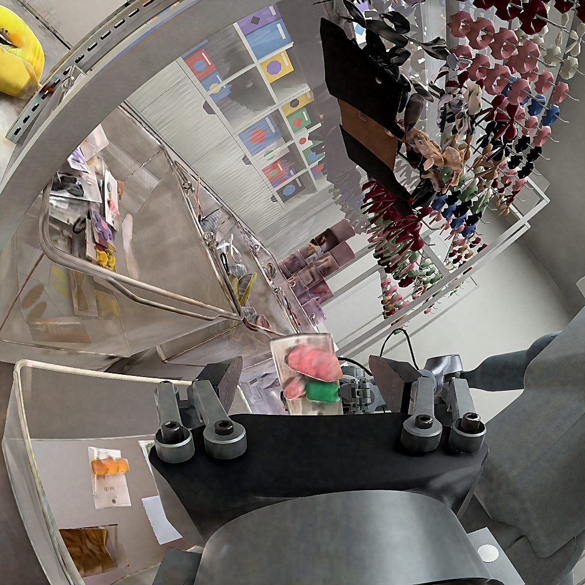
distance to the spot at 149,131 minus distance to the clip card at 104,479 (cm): 13.0
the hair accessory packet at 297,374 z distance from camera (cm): 26.2
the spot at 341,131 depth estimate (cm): 64.3
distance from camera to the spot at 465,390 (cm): 8.4
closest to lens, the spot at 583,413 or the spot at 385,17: spot at 583,413
